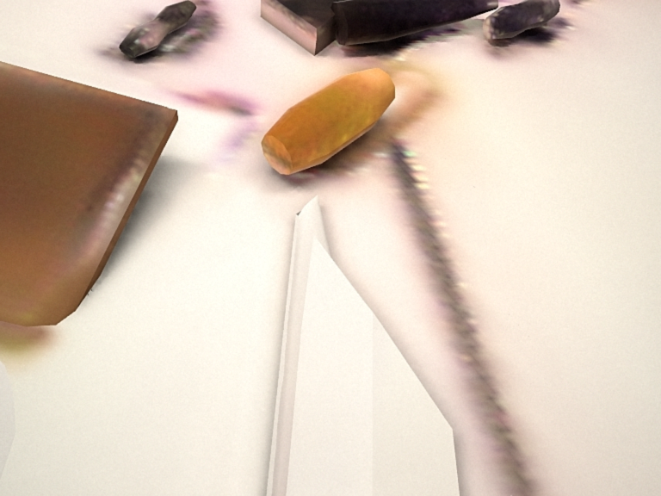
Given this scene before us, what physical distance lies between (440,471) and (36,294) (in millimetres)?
230

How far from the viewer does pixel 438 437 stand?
278mm

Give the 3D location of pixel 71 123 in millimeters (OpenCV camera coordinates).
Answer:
(-156, -75, 335)

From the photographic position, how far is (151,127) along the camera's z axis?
33.6 cm

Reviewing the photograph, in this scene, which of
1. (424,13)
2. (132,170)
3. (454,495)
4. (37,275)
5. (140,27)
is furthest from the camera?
(424,13)

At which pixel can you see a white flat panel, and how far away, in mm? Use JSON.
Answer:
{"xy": [401, 439], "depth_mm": 273}

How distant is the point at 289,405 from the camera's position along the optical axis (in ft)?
0.916

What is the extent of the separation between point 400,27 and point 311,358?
0.299 meters

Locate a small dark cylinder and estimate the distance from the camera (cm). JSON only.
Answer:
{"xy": [497, 26], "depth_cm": 48.1}

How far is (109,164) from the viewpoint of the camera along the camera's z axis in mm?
327

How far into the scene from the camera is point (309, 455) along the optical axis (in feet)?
0.871

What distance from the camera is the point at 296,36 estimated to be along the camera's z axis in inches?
18.09

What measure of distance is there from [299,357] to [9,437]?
0.467 feet

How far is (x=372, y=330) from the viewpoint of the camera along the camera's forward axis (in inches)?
11.96

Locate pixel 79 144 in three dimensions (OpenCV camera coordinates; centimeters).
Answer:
(-14.9, -6.2, 33.1)

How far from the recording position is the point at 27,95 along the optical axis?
0.341m

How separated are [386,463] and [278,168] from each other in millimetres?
196

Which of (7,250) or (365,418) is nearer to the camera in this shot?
(365,418)

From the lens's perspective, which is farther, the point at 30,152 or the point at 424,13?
the point at 424,13
